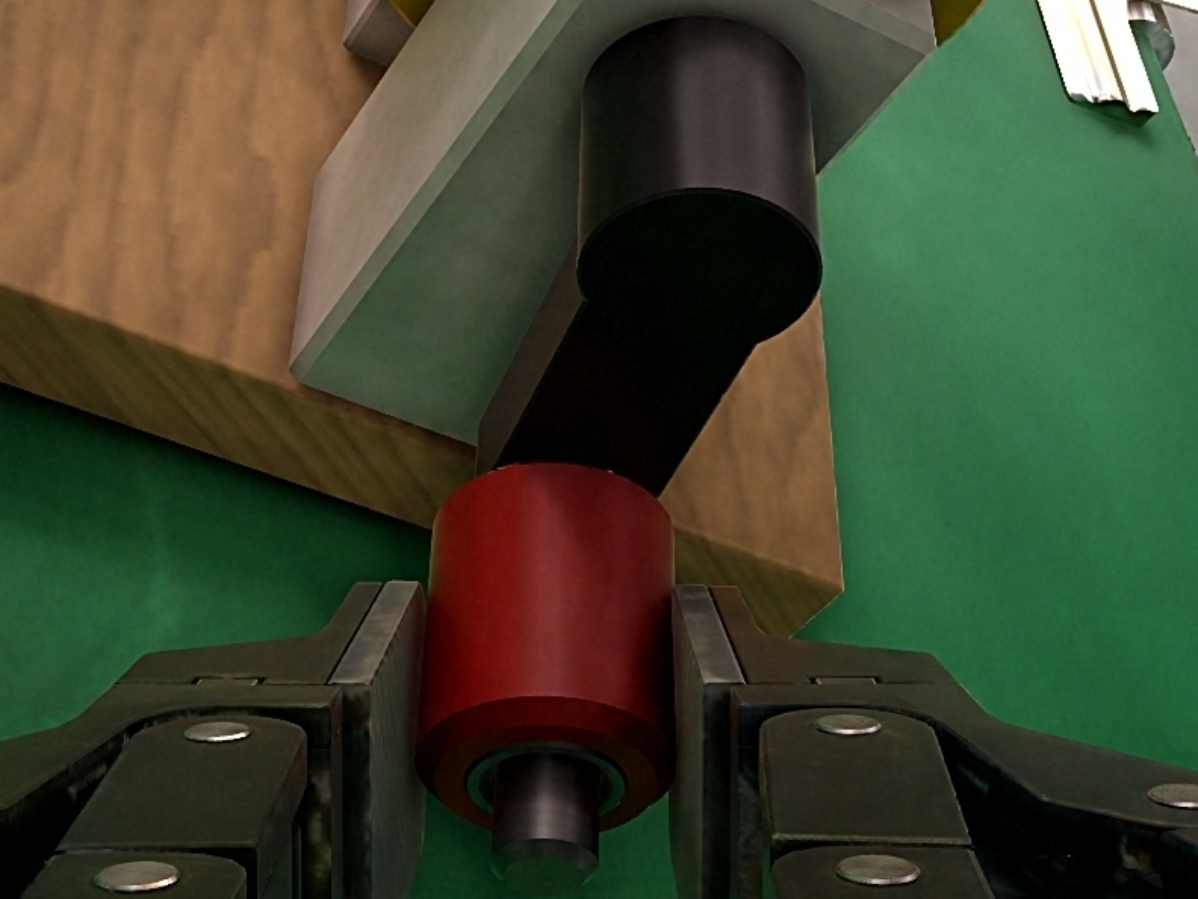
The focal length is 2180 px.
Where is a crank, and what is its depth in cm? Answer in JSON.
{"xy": [682, 108], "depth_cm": 15.9}
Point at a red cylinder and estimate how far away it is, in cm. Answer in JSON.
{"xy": [501, 668], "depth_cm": 16.1}
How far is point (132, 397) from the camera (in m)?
0.20
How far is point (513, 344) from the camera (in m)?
0.19
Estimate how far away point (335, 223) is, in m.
0.20
